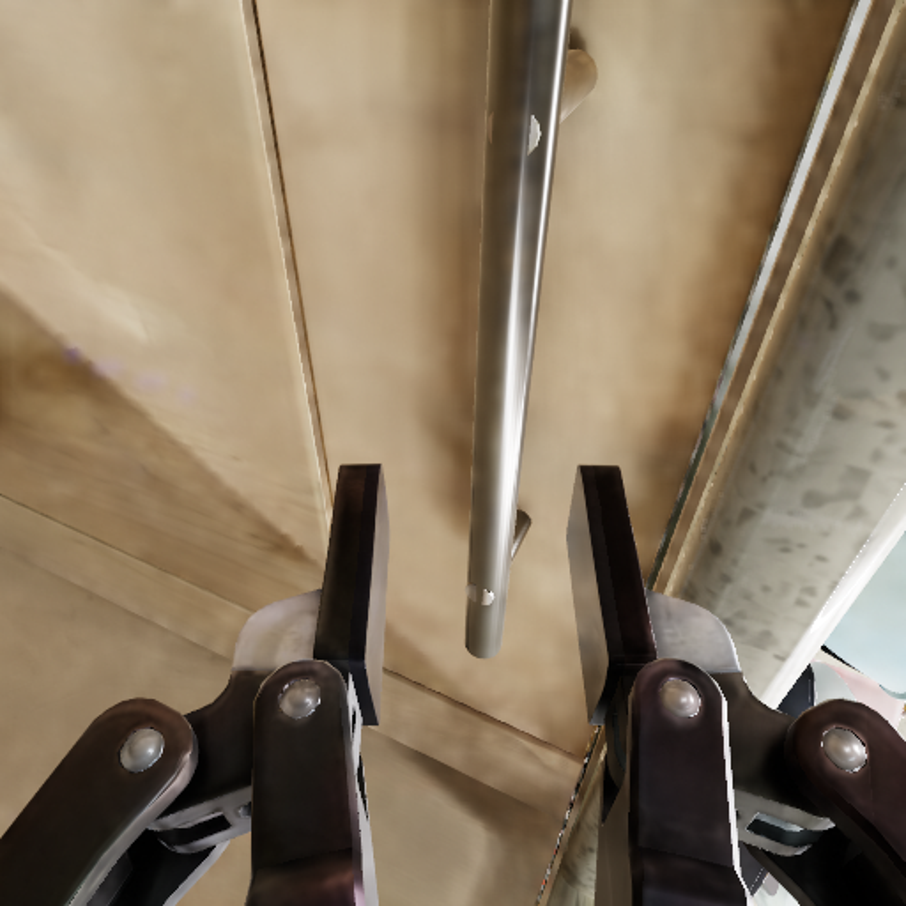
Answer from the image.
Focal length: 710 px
Lateral shift needed to align the end effector with the spot at pixel (x=745, y=422)? Round it. Answer: right: 5 cm
The spot at pixel (x=581, y=261) sits on which side of the fingers, left or right? Answer: right
How far forward until the jaws are level with the spot at pixel (x=581, y=261)? Round it. Answer: about 6 cm
